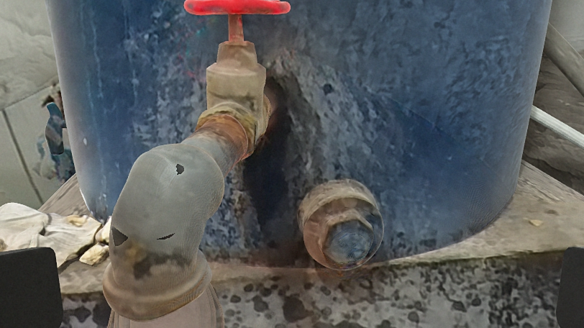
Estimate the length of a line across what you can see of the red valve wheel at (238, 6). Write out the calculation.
Real size ≈ 5.7 cm
Edge pixels: (184, 6), (290, 6)
Size in pixels = 290 - 184 = 106 px
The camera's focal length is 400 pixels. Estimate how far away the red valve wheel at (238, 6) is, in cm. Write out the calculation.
Distance from the camera = focal length · real size / size in pixels = 400 · 5.7 / 106 = 21.5 cm
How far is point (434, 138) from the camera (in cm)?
32.7
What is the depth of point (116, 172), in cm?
36.4
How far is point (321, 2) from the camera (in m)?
0.276
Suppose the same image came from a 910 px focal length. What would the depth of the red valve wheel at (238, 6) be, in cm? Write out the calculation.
Distance from the camera = focal length · real size / size in pixels = 910 · 5.7 / 106 = 48.9 cm
